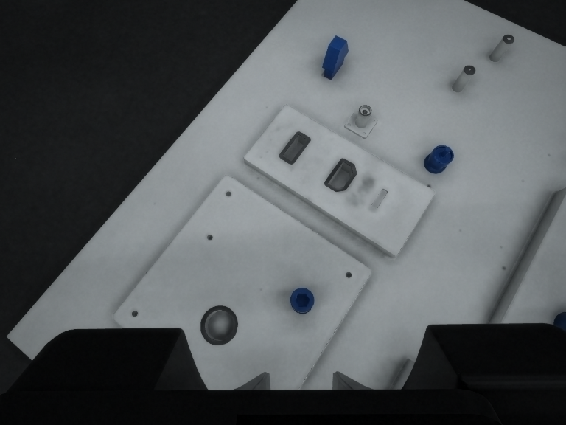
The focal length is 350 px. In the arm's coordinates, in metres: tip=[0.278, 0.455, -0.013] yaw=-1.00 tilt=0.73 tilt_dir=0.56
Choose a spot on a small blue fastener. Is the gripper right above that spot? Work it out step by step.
Small blue fastener: at (299, 297)
Spot straight below the gripper: (299, 367)
Error right in the picture ≈ 0.001 m
Error up in the picture ≈ 0.036 m
Picture right, in the arm's axes = (cos(yaw), sin(yaw)) = (cos(-1.00), sin(-1.00)) = (0.540, -0.841)
Picture up, in the arm's axes = (-sin(yaw), cos(yaw)) = (0.841, 0.540)
Move = error right · picture right + error up · picture up = 0.001 · (0.540, -0.841) + 0.036 · (0.841, 0.540) = (0.031, 0.019) m
Target = tip + move = (0.278, 0.455) + (0.031, 0.019) = (0.309, 0.474) m
Distance to move = √(0.031² + 0.019²) = 0.036 m
Lined up (within 0.02 m)? 0.036 ≥ 0.02, so no
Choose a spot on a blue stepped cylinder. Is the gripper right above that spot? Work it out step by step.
Blue stepped cylinder: at (439, 155)
Spot straight below the gripper: (299, 367)
Error right in the picture ≈ 0.092 m
Error up in the picture ≈ 0.124 m
Picture right, in the arm's axes = (cos(yaw), sin(yaw)) = (cos(-1.00), sin(-1.00)) = (0.540, -0.841)
Picture up, in the arm's axes = (-sin(yaw), cos(yaw)) = (0.841, 0.540)
Move = error right · picture right + error up · picture up = 0.092 · (0.540, -0.841) + 0.124 · (0.841, 0.540) = (0.154, -0.010) m
Target = tip + move = (0.278, 0.455) + (0.154, -0.010) = (0.432, 0.445) m
Distance to move = √(0.154² + (-0.010)²) = 0.154 m
Lined up (within 0.02 m)? 0.154 ≥ 0.02, so no
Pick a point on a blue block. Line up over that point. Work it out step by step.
Blue block: at (333, 56)
Spot straight below the gripper: (299, 367)
Error right in the picture ≈ 0.027 m
Error up in the picture ≈ 0.196 m
Picture right, in the arm's axes = (cos(yaw), sin(yaw)) = (cos(-1.00), sin(-1.00)) = (0.540, -0.841)
Picture up, in the arm's axes = (-sin(yaw), cos(yaw)) = (0.841, 0.540)
Move = error right · picture right + error up · picture up = 0.027 · (0.540, -0.841) + 0.196 · (0.841, 0.540) = (0.179, 0.083) m
Target = tip + move = (0.278, 0.455) + (0.179, 0.083) = (0.457, 0.538) m
Distance to move = √(0.179² + 0.083²) = 0.197 m
Lined up before the move (within 0.02 m)? 0.197 ≥ 0.02, so no
